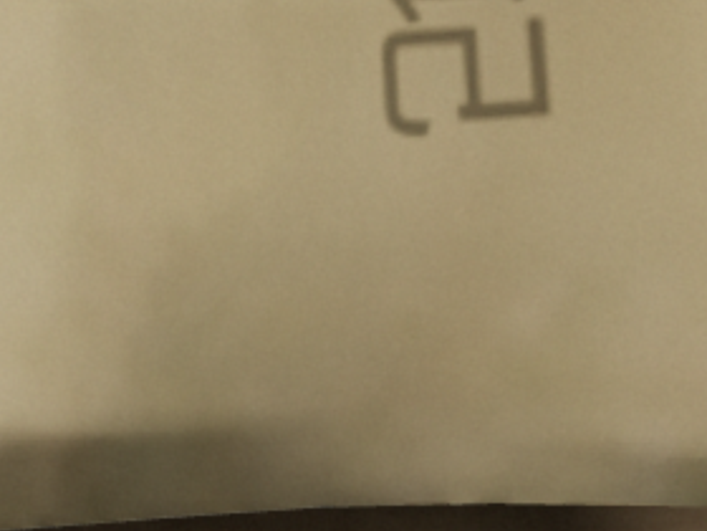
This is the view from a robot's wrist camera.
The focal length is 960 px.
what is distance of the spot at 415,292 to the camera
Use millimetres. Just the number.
100
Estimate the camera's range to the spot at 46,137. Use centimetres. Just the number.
9.4
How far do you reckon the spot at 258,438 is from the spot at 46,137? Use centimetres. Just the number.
3.7
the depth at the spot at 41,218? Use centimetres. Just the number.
9.3
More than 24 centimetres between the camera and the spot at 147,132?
no
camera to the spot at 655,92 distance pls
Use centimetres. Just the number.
9.9
